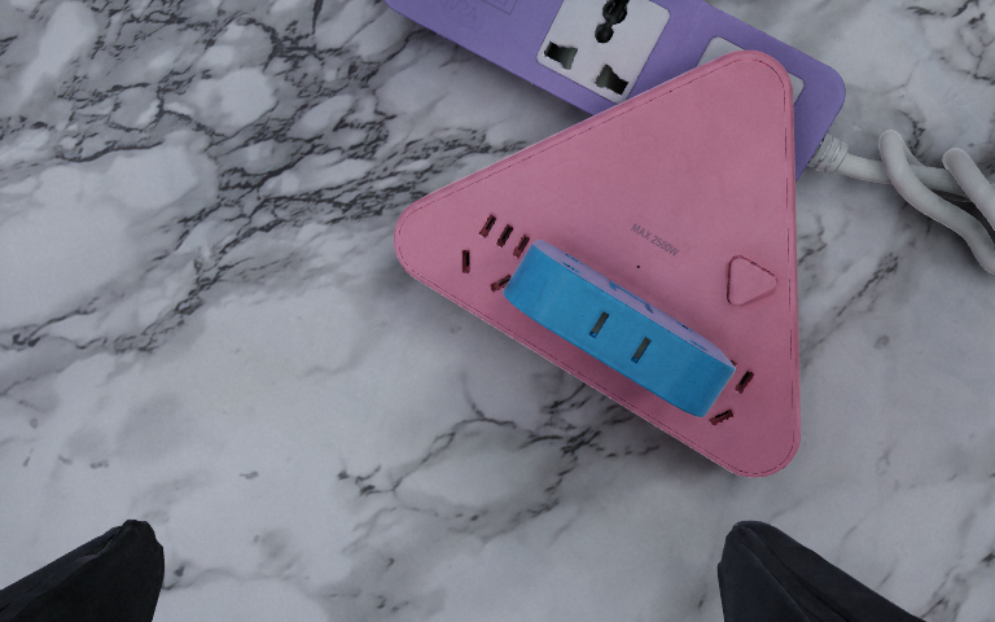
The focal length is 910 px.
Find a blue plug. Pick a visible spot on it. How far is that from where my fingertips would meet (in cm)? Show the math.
Where the fingertips would meet: at (438, 504), depth ≈ 13.6 cm
Blue plug: at (630, 328), depth ≈ 23.5 cm
Forward = object depth - fingertip depth = 23.5 - 13.6 = 9.9 cm
Right of the fingertips ≈ 4.3 cm
Down from the fingertips ≈ -2.5 cm
Straight-line distance = √(forward² + right² + down²) = √(9.9² + 4.3² + (-2.5)²) = 11.1 cm
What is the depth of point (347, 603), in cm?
32.0
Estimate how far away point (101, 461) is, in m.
0.33
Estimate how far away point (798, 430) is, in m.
0.29
